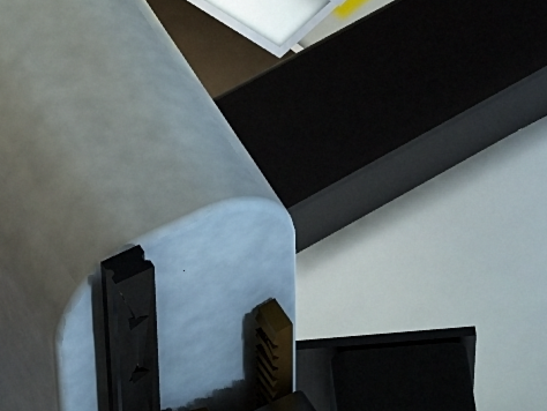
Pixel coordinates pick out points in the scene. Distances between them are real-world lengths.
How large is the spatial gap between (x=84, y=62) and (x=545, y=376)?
0.841 ft

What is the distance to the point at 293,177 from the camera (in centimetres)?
99.0

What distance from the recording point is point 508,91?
100.6cm

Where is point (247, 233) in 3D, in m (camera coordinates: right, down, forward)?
(-0.004, 0.005, 0.740)

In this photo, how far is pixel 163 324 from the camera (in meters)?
0.747

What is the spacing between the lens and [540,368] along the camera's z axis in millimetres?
982

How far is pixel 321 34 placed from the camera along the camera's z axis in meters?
1.077

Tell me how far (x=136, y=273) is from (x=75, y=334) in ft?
0.063

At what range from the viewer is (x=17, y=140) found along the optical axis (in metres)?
0.741

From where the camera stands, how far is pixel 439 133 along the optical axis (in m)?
1.000

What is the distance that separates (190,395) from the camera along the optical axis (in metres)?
0.767

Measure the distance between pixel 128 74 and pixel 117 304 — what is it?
4.3 centimetres

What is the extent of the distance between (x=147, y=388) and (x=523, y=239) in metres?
0.265

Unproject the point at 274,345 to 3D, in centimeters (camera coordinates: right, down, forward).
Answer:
(0.0, 2.3, 75.7)

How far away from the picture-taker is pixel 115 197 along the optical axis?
28.81 inches

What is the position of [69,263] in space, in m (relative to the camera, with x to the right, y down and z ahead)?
(-0.033, 0.009, 0.730)
